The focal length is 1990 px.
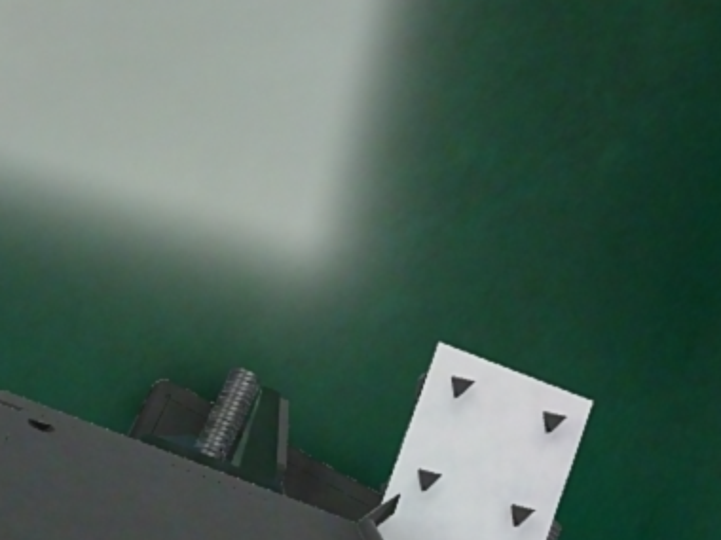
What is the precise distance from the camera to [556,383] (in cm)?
51.7

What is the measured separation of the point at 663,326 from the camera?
53.1 cm

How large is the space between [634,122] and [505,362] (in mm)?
84

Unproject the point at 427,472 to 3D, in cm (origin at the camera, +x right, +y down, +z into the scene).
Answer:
(1.1, 3.2, 31.4)

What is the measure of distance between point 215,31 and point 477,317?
0.104 meters

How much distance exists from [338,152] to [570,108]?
68 millimetres

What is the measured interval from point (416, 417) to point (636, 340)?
0.220 metres

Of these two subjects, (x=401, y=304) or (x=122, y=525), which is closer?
(x=122, y=525)

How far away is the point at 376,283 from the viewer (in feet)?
1.693

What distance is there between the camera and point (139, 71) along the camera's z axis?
52.3cm

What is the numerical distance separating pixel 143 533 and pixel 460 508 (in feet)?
0.186

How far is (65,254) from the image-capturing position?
49.8 centimetres

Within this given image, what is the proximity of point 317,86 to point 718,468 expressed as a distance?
14.6 cm

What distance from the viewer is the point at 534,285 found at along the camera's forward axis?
0.527 m

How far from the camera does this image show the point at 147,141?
1.691 feet

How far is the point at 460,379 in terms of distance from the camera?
1.041 ft

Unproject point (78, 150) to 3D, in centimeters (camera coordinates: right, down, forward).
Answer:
(-7.2, -3.1, 51.0)

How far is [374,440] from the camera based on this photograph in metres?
0.499

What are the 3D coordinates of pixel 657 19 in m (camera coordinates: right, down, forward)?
(0.084, -0.070, 0.568)
